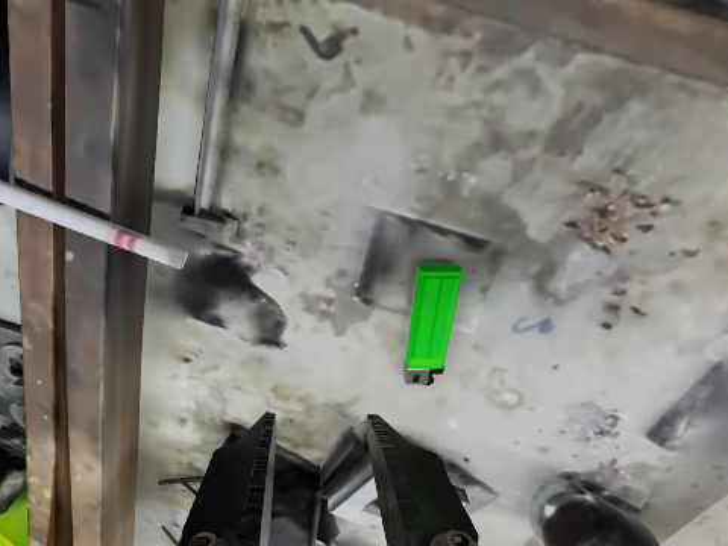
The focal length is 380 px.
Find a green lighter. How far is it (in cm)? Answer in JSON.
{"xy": [434, 332], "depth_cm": 21.1}
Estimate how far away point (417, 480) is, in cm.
8.7
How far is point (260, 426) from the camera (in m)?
0.114
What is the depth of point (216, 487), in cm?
8.3
